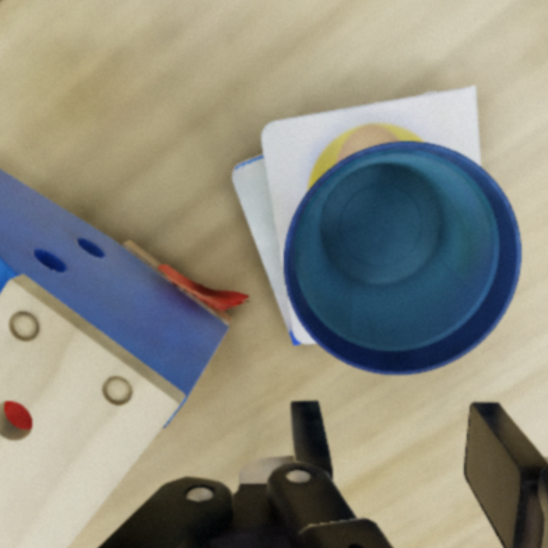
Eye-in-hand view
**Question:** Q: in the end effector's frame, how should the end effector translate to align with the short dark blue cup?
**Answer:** 40 mm to the right; 26 mm up

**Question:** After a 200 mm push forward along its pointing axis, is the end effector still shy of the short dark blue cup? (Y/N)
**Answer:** N

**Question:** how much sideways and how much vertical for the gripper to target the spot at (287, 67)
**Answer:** 24 mm to the left; 103 mm up

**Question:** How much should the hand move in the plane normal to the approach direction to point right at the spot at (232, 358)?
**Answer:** 52 mm to the left; 38 mm down

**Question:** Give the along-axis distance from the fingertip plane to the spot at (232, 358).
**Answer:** 169 mm

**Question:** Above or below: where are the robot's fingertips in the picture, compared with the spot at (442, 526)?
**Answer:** above

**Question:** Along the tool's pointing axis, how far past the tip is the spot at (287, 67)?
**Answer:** 170 mm

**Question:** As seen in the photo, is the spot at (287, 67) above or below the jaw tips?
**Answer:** above

